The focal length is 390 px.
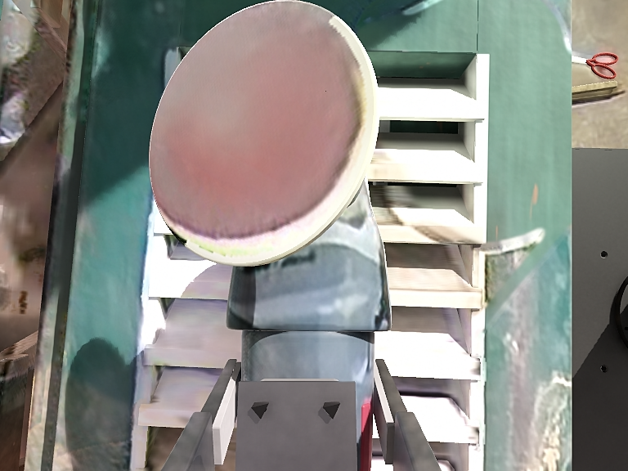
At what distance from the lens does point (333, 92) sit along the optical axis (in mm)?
122

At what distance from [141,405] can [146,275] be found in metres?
0.084

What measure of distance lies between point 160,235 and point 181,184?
128 millimetres

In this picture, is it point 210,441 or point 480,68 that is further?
point 480,68

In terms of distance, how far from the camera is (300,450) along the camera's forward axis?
0.086 metres

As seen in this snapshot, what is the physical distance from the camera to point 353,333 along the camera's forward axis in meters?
0.166

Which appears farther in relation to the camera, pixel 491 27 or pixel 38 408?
pixel 38 408

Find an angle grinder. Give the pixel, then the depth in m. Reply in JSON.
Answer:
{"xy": [255, 87], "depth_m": 0.136}

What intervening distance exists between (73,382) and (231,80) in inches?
9.12

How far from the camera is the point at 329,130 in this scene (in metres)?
0.121

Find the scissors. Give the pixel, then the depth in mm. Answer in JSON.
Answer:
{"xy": [596, 62], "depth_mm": 1122}

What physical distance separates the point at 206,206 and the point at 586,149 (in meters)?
0.773

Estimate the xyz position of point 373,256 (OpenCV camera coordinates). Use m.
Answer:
(0.026, 0.009, 0.170)

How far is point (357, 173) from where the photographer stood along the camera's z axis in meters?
0.115

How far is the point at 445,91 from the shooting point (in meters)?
0.271

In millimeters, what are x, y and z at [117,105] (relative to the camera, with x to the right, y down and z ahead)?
(-137, -91, 270)

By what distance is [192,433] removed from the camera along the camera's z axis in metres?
0.134

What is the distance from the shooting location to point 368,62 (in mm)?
118

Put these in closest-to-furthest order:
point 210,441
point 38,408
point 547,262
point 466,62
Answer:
point 210,441
point 547,262
point 466,62
point 38,408
